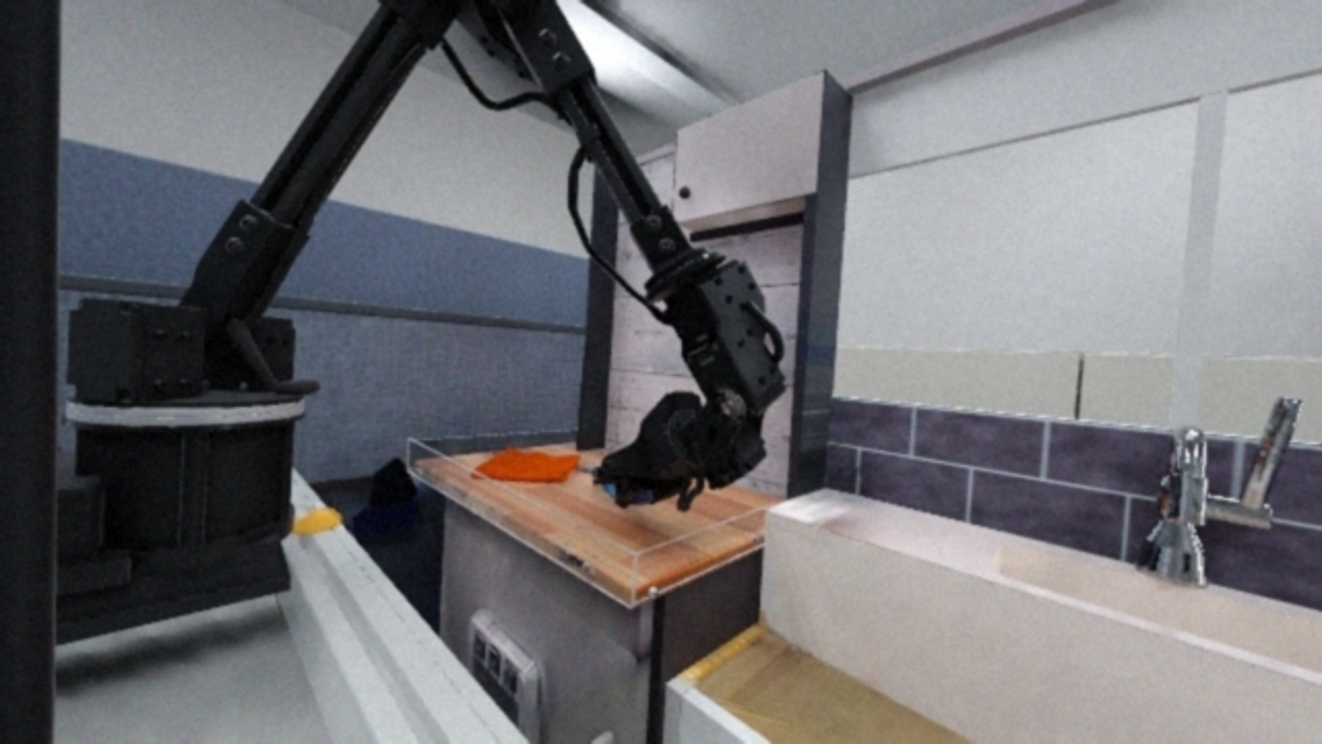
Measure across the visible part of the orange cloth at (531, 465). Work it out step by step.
True span ≈ 10.9 cm
Edge pixels: (481, 462), (571, 469)
Span in pixels = √((571 - 481)² + (469 - 462)²) = 90 px
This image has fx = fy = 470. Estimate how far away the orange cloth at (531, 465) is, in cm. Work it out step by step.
Depth = focal length · true span / span in pixels = 470 · 10.9 / 90 = 56.9 cm
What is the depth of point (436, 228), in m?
0.644
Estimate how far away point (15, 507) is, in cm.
12.0
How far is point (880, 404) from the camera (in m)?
0.434
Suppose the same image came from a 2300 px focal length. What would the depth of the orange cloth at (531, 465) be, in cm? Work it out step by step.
Depth = focal length · true span / span in pixels = 2300 · 10.9 / 90 = 278.6 cm
